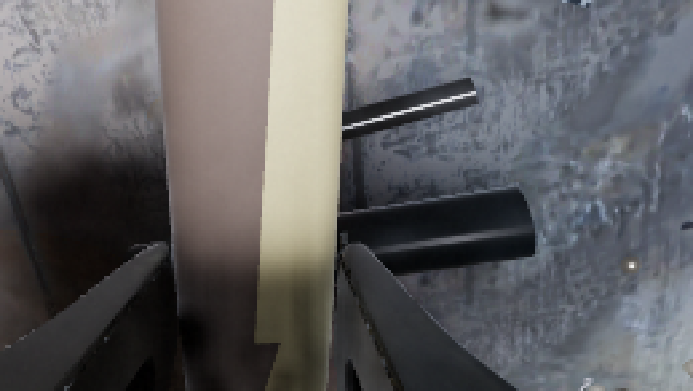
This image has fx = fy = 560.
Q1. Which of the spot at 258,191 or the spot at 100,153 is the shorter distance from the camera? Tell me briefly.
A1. It looks like the spot at 258,191 is nearer.

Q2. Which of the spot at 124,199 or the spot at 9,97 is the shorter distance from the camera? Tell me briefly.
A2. It looks like the spot at 9,97 is nearer.

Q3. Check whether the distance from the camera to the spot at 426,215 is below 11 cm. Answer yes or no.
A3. No.

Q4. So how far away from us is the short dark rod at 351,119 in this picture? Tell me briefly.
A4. I'd say 15.9 cm.

